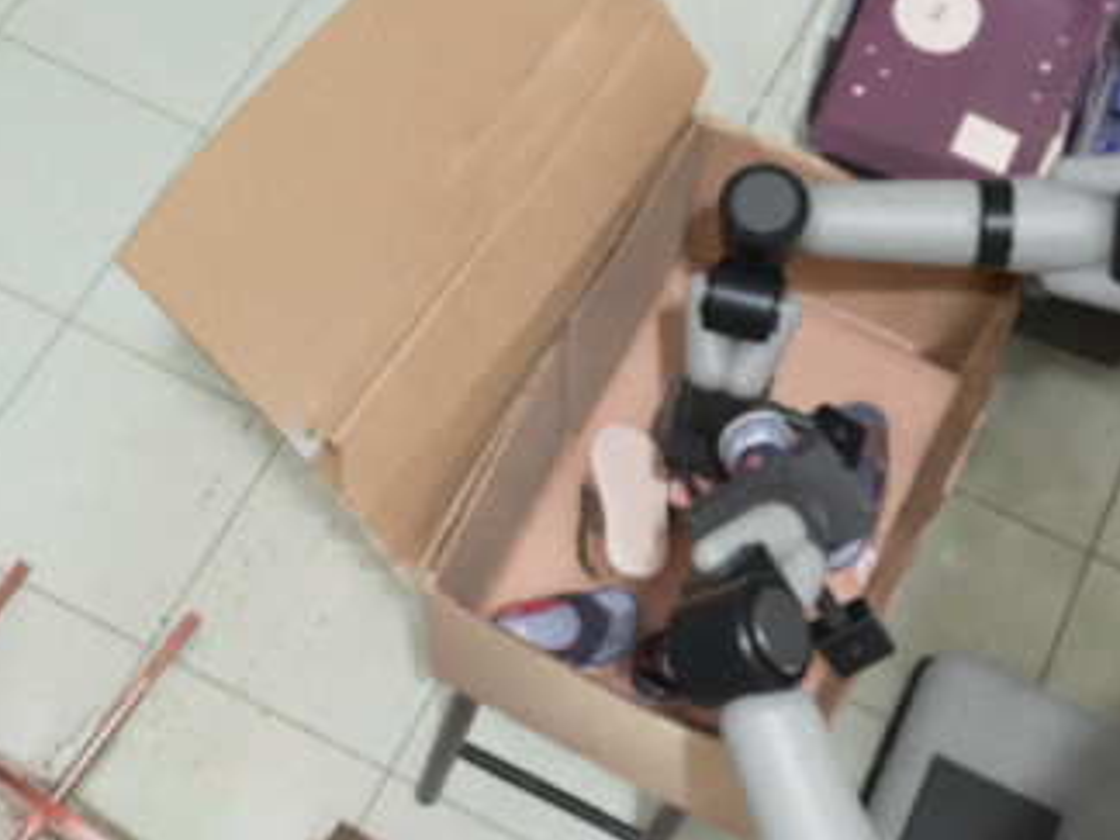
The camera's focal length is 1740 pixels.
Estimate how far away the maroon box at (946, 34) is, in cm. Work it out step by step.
True span: about 29.0 cm
Endpoints: (864, 2), (1088, 90)
Apparent span = sqrt((1088 - 864)^2 + (90 - 2)^2) = 241 px
Distance from the camera = focal length * true span / apparent span = 1740 * 29.0 / 241 = 209.4 cm
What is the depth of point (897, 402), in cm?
154.5
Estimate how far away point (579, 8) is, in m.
1.249
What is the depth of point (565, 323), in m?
1.326
